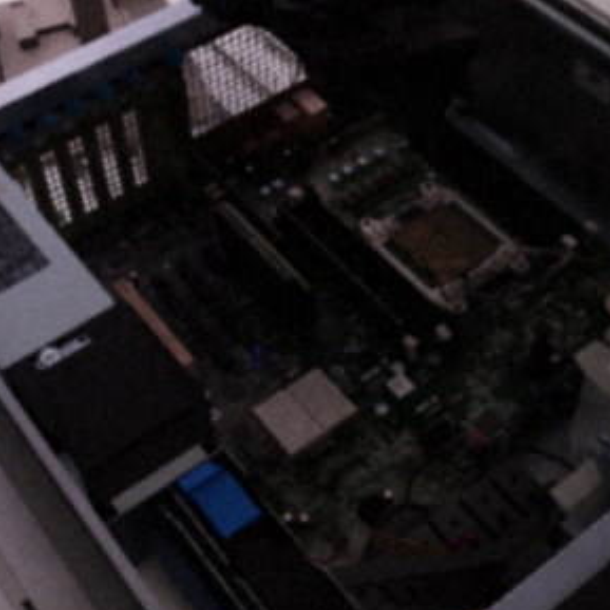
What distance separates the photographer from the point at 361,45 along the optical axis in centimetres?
55.6

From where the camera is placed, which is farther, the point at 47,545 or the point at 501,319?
the point at 501,319

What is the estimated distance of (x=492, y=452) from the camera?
26.55 inches

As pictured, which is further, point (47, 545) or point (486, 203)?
point (486, 203)

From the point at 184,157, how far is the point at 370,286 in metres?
0.151

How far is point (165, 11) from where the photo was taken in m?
0.704

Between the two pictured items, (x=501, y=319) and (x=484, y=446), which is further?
(x=501, y=319)

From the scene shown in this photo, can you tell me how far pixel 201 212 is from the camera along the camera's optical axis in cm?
80.3

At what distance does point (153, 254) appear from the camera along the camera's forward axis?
30.73 inches

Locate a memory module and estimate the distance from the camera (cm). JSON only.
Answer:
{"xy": [286, 220], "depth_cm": 76.4}

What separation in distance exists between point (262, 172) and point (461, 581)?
371 mm

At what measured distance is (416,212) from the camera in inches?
31.23

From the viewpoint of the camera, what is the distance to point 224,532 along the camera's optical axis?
1.597ft

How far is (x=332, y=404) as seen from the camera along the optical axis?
68.5 cm

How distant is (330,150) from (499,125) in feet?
0.407

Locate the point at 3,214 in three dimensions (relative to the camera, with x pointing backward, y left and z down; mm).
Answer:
(-608, 163, -49)

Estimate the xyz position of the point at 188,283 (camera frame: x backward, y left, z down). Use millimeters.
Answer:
(-758, 78, -14)

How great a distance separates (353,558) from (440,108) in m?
0.255
